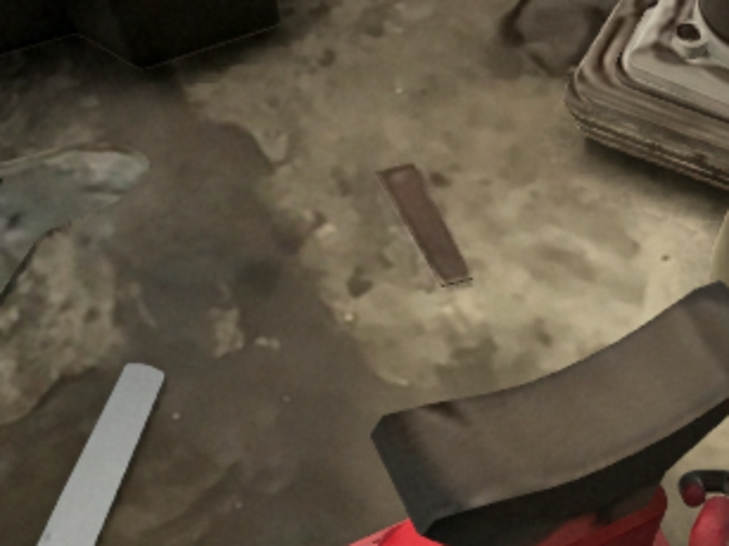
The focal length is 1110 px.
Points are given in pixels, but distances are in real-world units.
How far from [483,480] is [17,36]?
536 millimetres

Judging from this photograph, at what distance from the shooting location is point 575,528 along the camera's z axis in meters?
0.266

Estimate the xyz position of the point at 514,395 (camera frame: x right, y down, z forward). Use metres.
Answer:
(0.034, 0.028, 0.249)

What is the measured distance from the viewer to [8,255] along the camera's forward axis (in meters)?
0.618

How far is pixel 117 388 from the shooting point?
0.574 m

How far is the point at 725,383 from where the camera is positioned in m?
0.240

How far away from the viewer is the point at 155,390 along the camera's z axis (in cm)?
57.1

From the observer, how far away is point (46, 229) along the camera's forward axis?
629 mm

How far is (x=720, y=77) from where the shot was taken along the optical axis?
1.868ft

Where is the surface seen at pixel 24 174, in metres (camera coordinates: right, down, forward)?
(-0.185, -0.052, 0.645)

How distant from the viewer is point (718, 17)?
55.7cm

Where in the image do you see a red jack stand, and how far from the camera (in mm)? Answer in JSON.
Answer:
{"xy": [528, 478], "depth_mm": 235}
